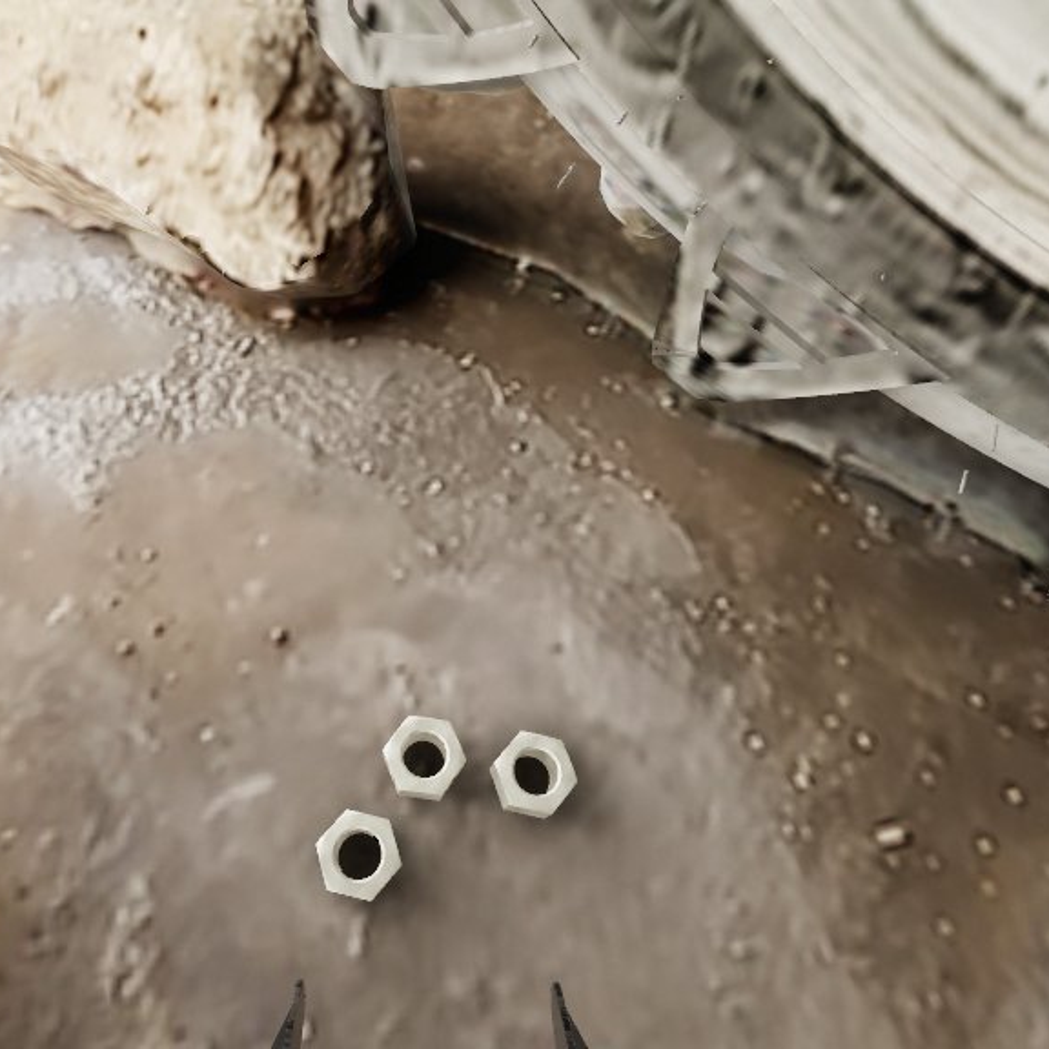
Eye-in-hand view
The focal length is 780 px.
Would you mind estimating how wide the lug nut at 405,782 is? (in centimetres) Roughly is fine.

2 cm

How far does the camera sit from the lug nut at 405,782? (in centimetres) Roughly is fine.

21 cm

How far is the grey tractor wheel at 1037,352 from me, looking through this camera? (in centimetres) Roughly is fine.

19 cm

